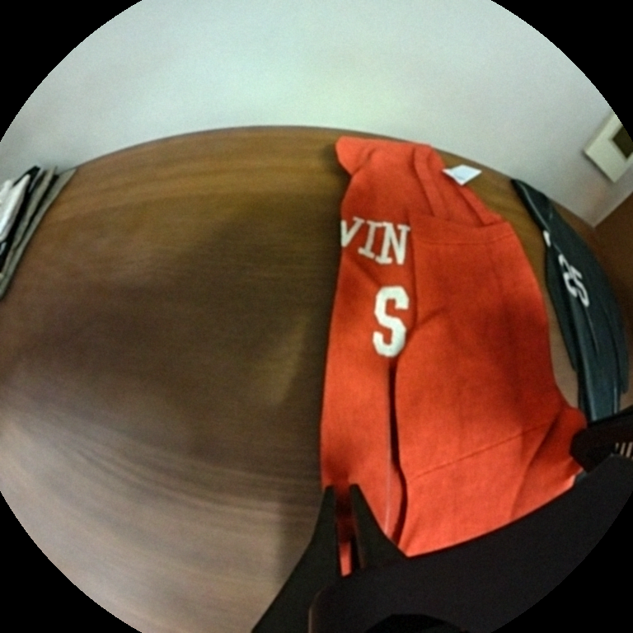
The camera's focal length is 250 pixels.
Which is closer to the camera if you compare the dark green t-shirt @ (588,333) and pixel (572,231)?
The dark green t-shirt @ (588,333)
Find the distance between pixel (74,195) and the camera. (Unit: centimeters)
21.7 centimeters
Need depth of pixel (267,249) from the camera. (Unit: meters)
0.191 meters
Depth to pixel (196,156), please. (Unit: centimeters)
23.6 centimeters
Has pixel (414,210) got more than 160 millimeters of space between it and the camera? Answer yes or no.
Yes
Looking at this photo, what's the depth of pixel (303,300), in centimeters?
17.7 centimeters
